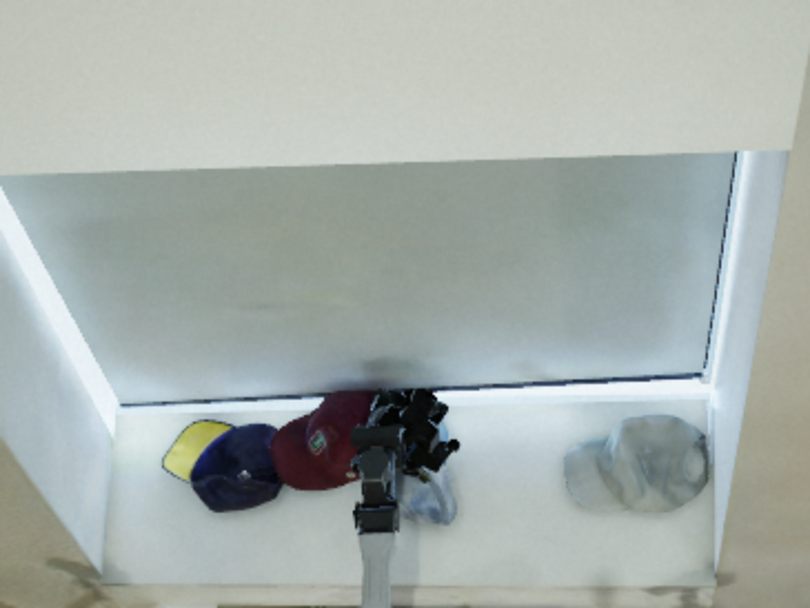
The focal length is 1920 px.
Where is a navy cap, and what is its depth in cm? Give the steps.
Position in the image: (229, 484)
Opposite edges: (162, 465), (274, 465)
Size in the image = 274 - 162 = 112 px
True size ≈ 23.2 cm
Distance = focal length · true size / size in the image = 1920 · 23.2 / 112 = 397.7 cm
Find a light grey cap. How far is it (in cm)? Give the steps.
Position in the image: (640, 453)
Opposite edges: (563, 463), (709, 463)
Size in the image = 709 - 563 = 146 px
True size ≈ 28.6 cm
Distance = focal length · true size / size in the image = 1920 · 28.6 / 146 = 376.1 cm
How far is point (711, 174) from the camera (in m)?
3.122
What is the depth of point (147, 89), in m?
2.229
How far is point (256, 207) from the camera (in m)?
3.238
